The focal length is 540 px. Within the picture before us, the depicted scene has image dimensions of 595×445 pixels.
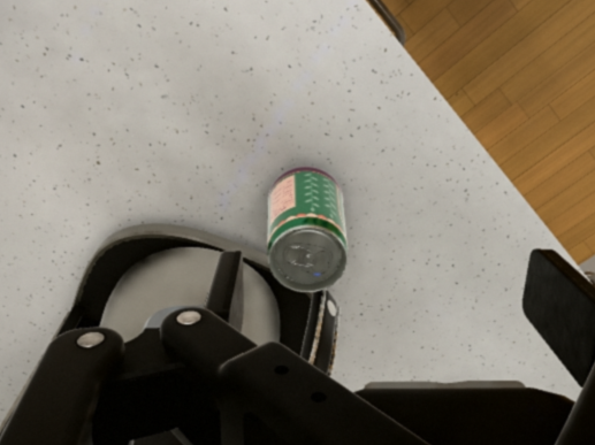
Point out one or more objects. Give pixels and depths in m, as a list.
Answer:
- green can [315,196]: 0.365 m

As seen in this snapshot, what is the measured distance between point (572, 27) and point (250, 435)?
1385 millimetres

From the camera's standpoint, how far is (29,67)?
1.228 feet

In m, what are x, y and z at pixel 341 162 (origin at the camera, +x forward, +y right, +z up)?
(0.410, 0.034, 0.046)

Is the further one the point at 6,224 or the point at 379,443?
the point at 6,224

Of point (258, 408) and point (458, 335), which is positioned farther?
point (458, 335)

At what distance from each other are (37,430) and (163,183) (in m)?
0.346

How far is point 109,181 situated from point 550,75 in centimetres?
118.7

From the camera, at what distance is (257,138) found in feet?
1.314

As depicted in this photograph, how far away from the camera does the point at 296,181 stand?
1.263 feet

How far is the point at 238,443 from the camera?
9.6 cm

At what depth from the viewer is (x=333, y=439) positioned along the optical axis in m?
0.076

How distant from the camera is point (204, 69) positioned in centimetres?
37.5

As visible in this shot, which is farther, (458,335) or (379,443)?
(458,335)

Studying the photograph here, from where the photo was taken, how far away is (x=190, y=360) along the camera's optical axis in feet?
0.338

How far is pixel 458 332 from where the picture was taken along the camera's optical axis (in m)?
0.495

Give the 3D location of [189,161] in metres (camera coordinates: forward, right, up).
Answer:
(0.410, -0.082, 0.047)

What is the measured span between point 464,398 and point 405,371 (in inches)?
17.50
